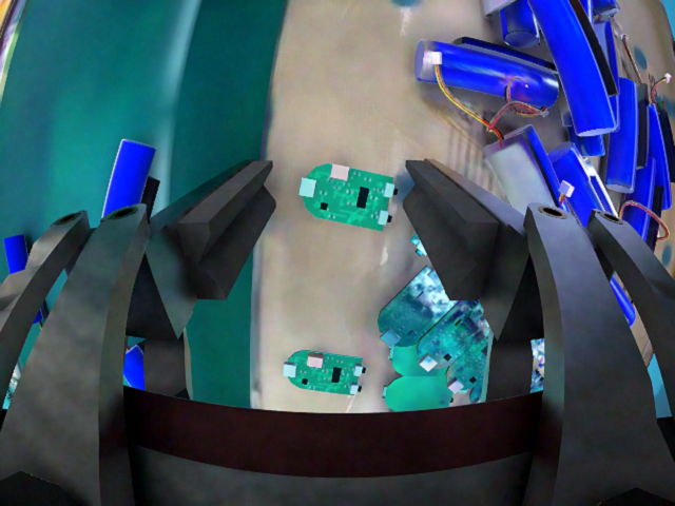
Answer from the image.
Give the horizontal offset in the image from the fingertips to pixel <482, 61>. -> 2.3 inches right
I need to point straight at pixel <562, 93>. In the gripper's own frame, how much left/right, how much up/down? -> 4.3 inches right, then 2.0 inches up
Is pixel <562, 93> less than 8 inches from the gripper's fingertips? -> Yes
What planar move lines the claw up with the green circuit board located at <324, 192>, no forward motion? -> 0.3 inches left, then 0.3 inches down
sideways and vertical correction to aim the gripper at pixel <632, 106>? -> 6.5 inches right, then 2.2 inches up
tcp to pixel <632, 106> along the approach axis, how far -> Around 0.3 inches
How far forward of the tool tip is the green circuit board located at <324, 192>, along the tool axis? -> Around 0.3 inches
